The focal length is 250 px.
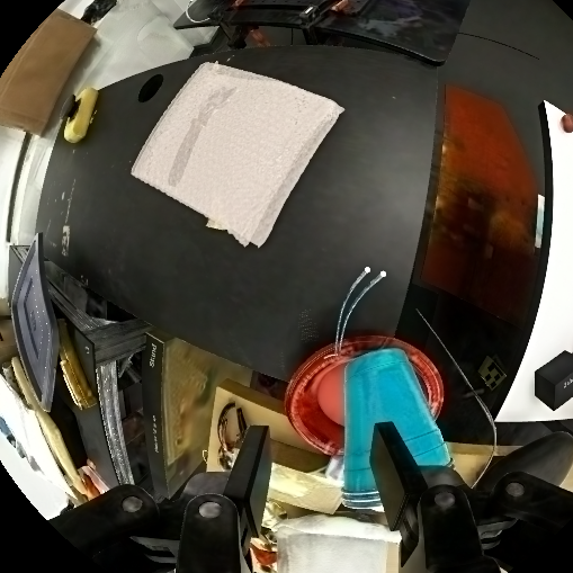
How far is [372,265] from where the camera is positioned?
0.904ft

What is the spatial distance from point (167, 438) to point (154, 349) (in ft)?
0.91

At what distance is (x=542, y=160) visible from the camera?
2.139 ft

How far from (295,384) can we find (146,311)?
0.28 metres

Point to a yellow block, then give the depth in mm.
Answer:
[83,105], 370 mm

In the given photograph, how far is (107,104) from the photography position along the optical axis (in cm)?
38.8

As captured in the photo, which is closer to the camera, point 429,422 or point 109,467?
point 429,422

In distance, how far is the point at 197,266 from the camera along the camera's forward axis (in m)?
0.34

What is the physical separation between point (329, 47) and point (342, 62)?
0.140 ft

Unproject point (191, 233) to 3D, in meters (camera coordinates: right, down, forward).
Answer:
(-0.136, -0.074, 0.336)

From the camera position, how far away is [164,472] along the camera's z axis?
0.54 m

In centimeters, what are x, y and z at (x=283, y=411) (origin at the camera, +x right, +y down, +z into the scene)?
(-0.7, 16.7, 30.7)

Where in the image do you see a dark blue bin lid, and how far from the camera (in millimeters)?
[34, 329], 363 millimeters

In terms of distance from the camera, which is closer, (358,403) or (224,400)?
(358,403)

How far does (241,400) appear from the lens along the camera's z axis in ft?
1.03

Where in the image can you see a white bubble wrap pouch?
(208, 137)

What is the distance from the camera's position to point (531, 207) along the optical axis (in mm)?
709

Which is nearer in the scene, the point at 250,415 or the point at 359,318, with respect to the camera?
the point at 359,318

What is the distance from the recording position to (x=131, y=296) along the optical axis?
385 mm

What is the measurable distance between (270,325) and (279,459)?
181 millimetres
